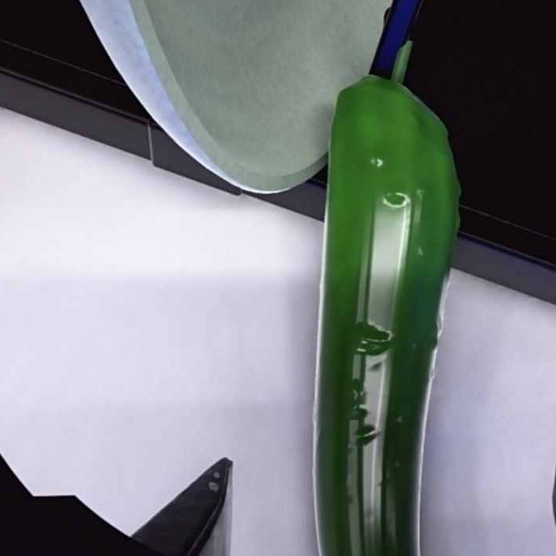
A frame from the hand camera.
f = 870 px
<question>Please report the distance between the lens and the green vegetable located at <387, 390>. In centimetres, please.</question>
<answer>19.1 cm</answer>
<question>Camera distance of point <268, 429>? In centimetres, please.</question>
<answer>21.8 cm</answer>
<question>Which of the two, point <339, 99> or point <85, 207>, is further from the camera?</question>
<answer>point <85, 207></answer>
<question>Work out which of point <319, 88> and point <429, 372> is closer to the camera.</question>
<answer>point <429, 372></answer>
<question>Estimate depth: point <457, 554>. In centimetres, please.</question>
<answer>21.1 cm</answer>
